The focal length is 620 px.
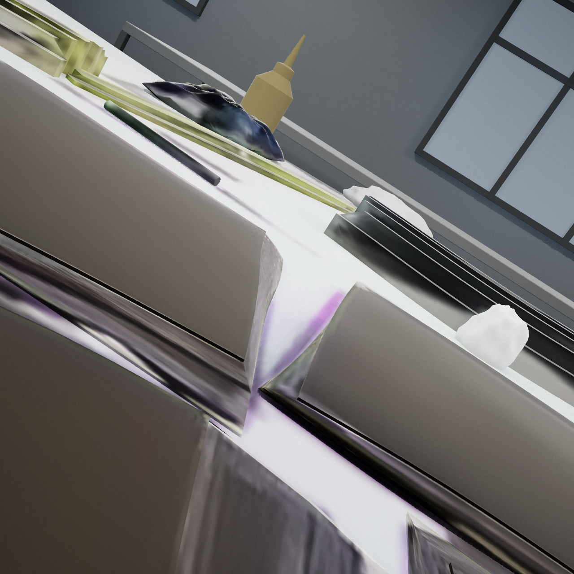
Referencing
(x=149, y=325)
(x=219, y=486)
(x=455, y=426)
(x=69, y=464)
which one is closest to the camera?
(x=69, y=464)

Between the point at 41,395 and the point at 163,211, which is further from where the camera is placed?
the point at 163,211

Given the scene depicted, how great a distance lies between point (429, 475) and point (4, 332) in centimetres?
12.9

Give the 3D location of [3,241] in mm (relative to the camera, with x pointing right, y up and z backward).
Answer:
(-79, 13, -174)

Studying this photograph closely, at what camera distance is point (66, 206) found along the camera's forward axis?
0.721 feet

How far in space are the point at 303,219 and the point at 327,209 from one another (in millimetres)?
189

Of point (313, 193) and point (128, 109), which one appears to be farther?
point (313, 193)

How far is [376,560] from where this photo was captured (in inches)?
5.73

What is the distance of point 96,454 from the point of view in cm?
11.5

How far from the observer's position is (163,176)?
35.0 cm

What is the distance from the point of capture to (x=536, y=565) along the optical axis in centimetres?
18.4

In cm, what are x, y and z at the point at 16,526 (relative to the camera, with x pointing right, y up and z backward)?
(-4.0, -3.5, -9.1)

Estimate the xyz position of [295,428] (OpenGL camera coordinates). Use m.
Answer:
(0.003, -0.042, -0.186)

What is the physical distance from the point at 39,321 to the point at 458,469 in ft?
0.463

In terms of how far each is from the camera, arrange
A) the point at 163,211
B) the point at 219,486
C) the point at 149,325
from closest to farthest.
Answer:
the point at 219,486 → the point at 149,325 → the point at 163,211

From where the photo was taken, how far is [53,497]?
10.0cm

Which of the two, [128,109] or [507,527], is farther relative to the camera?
[128,109]

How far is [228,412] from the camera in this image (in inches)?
6.60

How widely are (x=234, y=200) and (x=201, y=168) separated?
35 mm

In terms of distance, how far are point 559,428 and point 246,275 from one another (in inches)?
8.19

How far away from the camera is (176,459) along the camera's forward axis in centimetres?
12.7

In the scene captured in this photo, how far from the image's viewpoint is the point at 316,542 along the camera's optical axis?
13.5 centimetres

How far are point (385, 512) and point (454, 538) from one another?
0.026m
